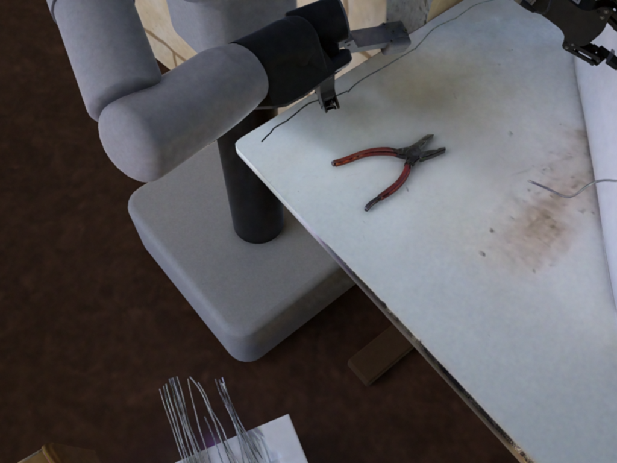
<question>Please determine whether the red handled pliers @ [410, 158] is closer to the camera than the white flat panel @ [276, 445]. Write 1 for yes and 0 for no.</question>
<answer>1</answer>
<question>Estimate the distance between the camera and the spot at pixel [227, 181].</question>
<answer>The camera is 54.3 inches from the spot at pixel [227, 181].</answer>
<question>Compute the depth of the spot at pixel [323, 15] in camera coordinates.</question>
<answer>Roughly 32.2 inches from the viewpoint.</answer>
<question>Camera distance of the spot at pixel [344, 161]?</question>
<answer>Looks like 42.1 inches.</answer>
